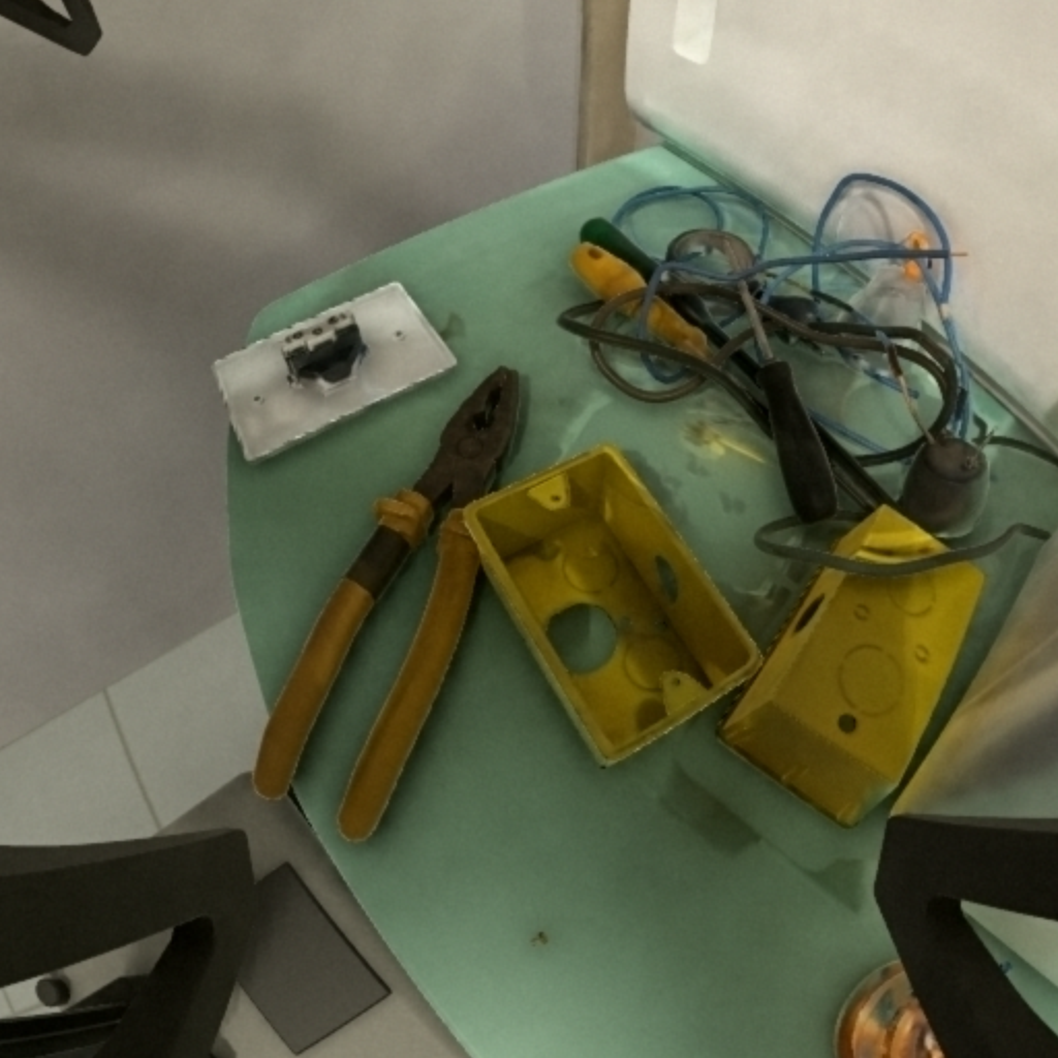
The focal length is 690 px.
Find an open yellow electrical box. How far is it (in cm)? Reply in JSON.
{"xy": [561, 540], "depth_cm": 29.3}
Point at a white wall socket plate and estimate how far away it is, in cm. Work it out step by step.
Pixel: (372, 344)
Edge pixels: (229, 415), (427, 322)
Size in the image = sqrt((427 - 229)^2 + (415 - 322)^2) = 219 px
Physical size ≈ 11.8 cm
Distance = focal length * physical size / size in the image = 690 * 11.8 / 219 = 37.2 cm
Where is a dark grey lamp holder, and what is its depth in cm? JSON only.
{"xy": [951, 494], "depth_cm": 26.8}
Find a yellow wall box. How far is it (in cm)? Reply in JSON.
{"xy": [899, 631], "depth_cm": 21.9}
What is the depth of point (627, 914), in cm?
20.4
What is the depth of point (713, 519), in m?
0.300
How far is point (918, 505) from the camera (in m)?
0.284
